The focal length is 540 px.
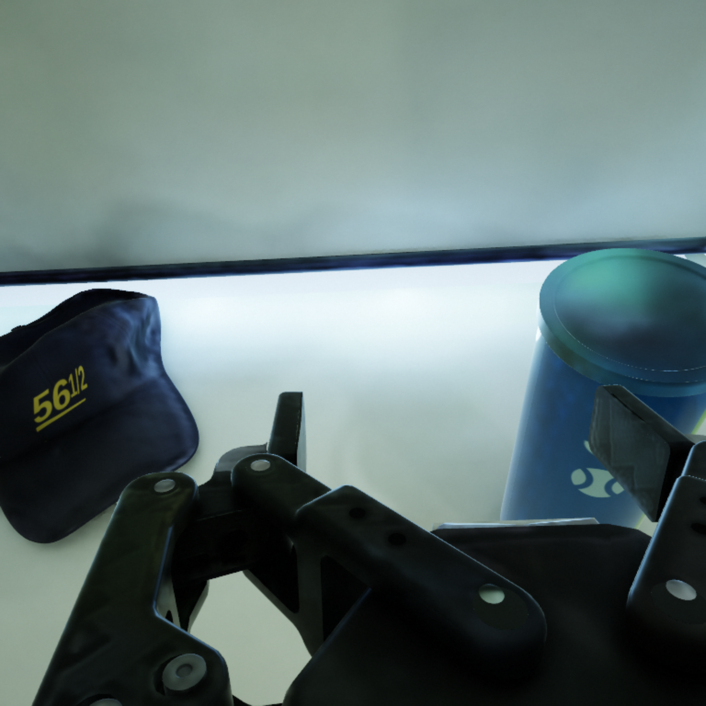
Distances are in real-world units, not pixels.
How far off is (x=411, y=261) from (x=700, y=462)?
0.428m

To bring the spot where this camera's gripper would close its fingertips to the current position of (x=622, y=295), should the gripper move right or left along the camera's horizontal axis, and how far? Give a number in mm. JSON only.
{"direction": "right", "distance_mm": 82}

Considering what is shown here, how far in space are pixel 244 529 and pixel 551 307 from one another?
0.525ft

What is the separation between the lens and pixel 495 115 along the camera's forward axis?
16.83 inches

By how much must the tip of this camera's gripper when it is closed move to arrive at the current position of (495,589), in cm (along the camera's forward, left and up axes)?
(-9.9, 0.9, -1.7)

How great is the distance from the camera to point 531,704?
0.065 metres

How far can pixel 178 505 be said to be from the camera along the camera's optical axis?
10.1 cm

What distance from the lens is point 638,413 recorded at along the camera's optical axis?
139mm

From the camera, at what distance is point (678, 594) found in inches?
2.87

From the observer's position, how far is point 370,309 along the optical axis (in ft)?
1.800

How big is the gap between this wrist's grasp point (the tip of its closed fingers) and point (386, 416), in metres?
0.283

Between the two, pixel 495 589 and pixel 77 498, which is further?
pixel 77 498

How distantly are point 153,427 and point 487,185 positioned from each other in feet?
1.152

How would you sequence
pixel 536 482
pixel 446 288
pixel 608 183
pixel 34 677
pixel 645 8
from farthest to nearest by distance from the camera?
pixel 446 288
pixel 608 183
pixel 645 8
pixel 34 677
pixel 536 482

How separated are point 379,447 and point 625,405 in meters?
0.300

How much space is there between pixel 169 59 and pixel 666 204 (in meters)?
0.431

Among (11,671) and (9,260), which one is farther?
(9,260)

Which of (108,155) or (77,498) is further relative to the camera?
(108,155)

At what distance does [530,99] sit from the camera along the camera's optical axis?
417 millimetres

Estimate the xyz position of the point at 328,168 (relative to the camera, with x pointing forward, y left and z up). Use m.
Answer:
(0.468, 0.021, 0.160)

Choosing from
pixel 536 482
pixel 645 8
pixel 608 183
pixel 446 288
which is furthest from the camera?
pixel 446 288

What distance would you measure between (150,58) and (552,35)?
298mm

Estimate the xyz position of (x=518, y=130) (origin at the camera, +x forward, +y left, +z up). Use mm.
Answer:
(435, -134, 180)

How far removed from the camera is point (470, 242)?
0.515m

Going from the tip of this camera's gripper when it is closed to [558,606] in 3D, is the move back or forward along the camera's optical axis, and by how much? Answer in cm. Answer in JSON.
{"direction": "back", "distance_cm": 9.3}

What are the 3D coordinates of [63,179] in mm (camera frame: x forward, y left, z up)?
(490, 263, 158)

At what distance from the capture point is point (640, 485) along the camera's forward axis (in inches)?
5.37
